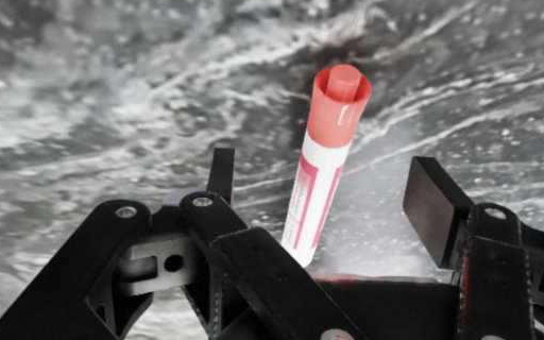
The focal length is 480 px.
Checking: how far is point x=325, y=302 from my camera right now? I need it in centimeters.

8 cm

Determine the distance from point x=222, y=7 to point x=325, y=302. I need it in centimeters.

10 cm

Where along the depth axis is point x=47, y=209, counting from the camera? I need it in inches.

9 in

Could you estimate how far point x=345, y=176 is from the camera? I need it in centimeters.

21 cm

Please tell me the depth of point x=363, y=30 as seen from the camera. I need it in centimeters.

15 cm

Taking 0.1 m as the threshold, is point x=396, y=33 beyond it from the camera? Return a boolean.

true

